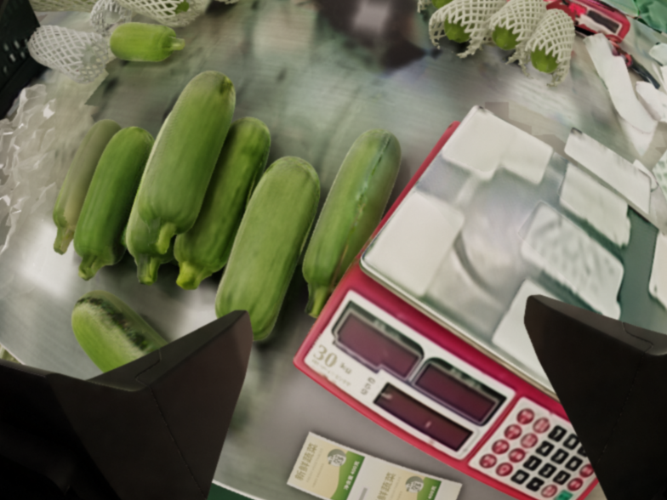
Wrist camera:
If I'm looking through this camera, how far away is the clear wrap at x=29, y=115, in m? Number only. 0.492
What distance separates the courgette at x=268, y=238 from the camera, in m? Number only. 0.329
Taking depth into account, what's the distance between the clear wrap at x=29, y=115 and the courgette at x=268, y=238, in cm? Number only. 58.0
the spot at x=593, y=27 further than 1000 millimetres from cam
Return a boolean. false
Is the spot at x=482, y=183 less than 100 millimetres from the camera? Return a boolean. false
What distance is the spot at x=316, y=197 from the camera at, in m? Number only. 0.369
